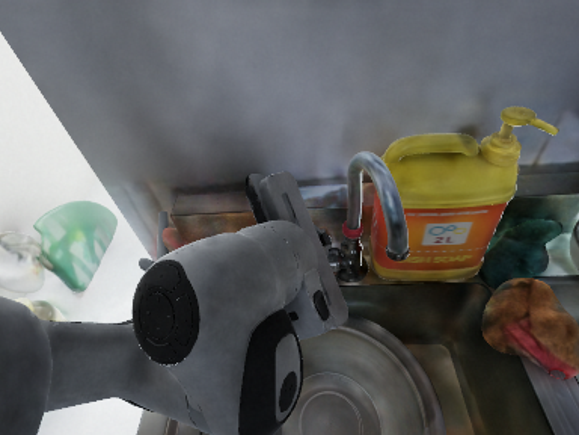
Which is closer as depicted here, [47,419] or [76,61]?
[76,61]

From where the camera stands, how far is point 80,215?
1484mm

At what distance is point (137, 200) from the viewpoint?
587 millimetres

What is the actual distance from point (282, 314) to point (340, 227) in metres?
0.277

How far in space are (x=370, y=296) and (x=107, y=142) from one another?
1.538 feet

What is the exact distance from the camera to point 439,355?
2.047 feet

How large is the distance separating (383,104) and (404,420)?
0.461 m

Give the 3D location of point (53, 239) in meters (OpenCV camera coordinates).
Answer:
(-0.960, 0.089, 1.338)

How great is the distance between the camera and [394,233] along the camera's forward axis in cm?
31.6

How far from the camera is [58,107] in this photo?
45.6 cm

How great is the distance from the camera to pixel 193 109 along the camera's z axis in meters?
0.454

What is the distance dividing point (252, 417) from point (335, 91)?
1.201 ft

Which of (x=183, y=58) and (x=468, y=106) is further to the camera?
(x=468, y=106)

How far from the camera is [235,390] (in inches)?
9.97

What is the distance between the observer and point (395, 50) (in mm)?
394

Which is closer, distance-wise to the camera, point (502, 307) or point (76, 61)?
point (76, 61)

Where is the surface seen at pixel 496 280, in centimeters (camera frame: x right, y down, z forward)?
(30.0, 9.1, 50.9)

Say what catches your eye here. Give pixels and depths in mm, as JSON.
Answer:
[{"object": "dark green cloth", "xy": [529, 254], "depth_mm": 508}, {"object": "tap spout", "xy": [400, 254], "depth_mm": 324}]
